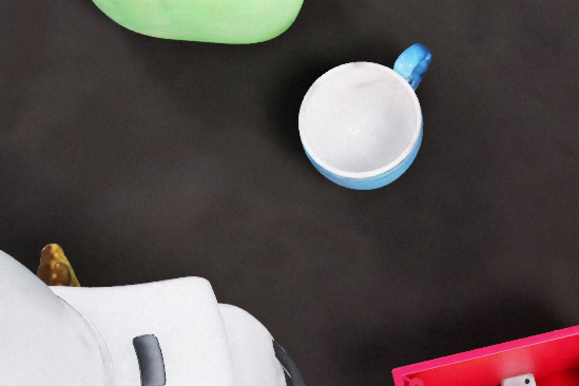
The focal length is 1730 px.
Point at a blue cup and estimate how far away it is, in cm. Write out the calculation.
Location: (370, 108)
Edge pixels: (353, 188), (368, 62)
Size in the image = √((368 − 353)² + (188 − 62)²) = 127 px
Real size ≈ 6.2 cm
Distance = focal length × real size ÷ size in the image = 1730 × 6.2 ÷ 127 = 84.5 cm
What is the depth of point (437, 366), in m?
0.770
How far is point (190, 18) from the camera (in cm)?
86.3
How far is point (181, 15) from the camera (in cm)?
86.0
